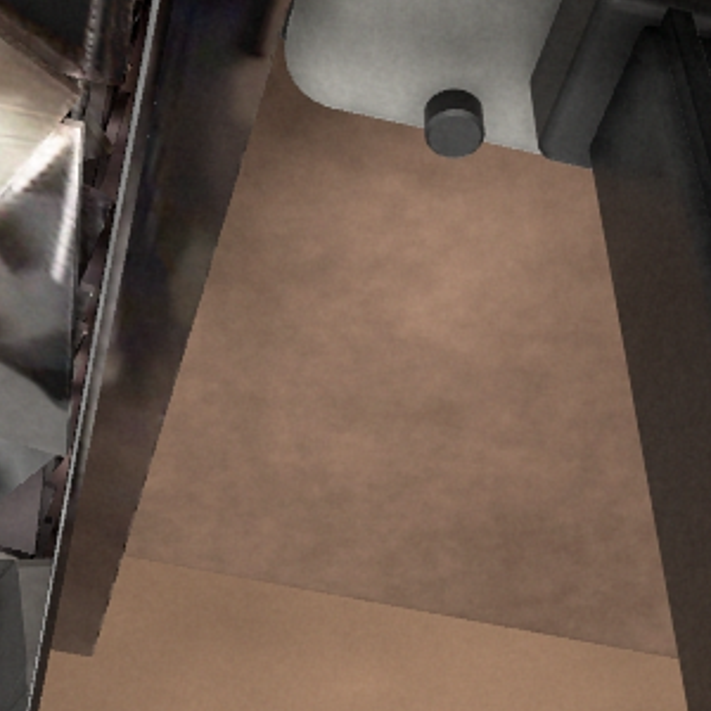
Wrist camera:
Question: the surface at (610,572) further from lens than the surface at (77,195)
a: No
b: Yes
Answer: b

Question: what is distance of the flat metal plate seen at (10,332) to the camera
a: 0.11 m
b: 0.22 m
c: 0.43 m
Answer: c

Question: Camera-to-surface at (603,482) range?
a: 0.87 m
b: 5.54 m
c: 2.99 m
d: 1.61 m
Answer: d

